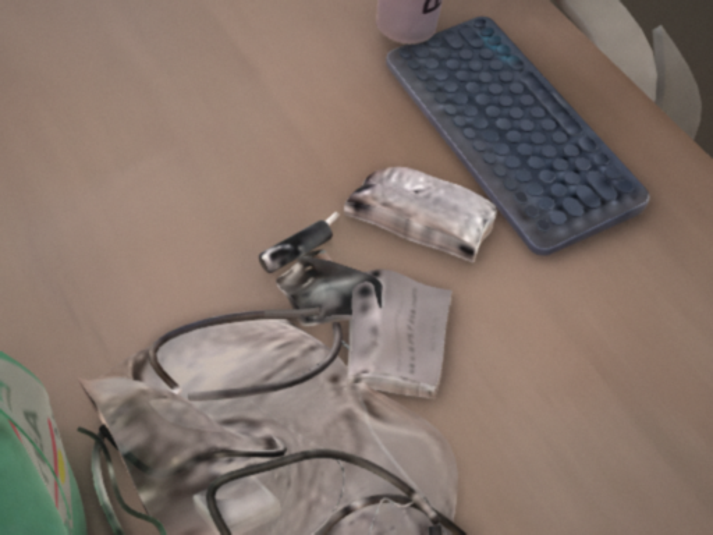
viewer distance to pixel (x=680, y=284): 78.4 centimeters
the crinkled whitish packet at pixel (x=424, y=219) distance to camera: 77.0 centimeters
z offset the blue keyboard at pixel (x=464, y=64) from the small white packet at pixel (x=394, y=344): 20.6 centimeters
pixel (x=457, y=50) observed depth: 92.2 centimeters
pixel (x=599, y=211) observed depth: 80.9 centimeters
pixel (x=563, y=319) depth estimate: 75.8 centimeters
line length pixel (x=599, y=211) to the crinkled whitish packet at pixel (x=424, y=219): 16.5 centimeters
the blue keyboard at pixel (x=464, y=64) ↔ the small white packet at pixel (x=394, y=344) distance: 34.5 centimeters
